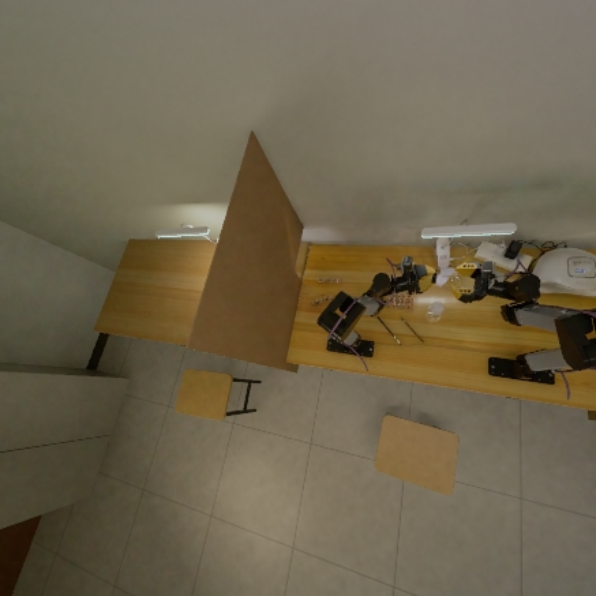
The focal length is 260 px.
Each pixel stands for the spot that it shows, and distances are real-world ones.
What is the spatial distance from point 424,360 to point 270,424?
1.265 m

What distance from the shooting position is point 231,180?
105.3 cm

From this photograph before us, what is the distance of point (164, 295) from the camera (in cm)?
153.2

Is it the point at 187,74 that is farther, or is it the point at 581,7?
the point at 187,74

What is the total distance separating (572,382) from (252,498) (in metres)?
1.849

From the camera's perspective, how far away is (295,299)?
122.7 cm

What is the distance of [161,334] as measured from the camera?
4.741ft

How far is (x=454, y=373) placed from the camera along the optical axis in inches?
37.52

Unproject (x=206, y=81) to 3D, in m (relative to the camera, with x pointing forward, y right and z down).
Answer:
(0.717, -0.224, -0.538)

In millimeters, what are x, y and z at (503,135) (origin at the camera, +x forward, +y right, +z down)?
(667, 530, -411)

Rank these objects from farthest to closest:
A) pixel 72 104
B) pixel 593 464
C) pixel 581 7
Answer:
pixel 593 464 > pixel 72 104 > pixel 581 7

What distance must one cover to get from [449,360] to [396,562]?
1301 mm

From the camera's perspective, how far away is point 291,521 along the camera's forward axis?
1.585m

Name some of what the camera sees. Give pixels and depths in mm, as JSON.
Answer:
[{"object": "white desk lamp", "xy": [498, 229], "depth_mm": 758}, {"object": "stool", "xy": [422, 452], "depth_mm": 1132}, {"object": "white uv nail lamp", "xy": [578, 272], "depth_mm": 851}, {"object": "brown screen", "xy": [242, 314], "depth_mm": 820}, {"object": "white power strip", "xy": [487, 254], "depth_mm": 1036}]

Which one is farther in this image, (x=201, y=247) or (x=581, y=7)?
(x=201, y=247)

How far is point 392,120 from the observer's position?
27.52 inches

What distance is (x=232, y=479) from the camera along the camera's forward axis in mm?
1786

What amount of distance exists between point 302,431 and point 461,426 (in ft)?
3.292
